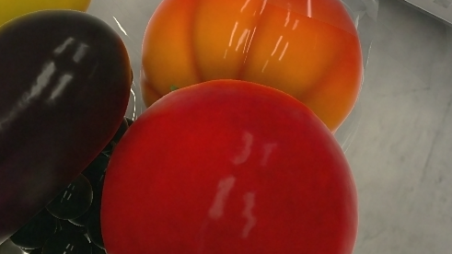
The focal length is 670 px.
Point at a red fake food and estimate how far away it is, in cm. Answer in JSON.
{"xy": [185, 200], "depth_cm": 16.4}
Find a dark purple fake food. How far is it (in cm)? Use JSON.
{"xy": [17, 144], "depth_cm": 16.7}
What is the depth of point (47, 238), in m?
0.224
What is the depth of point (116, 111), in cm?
17.9
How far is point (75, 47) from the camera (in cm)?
16.8
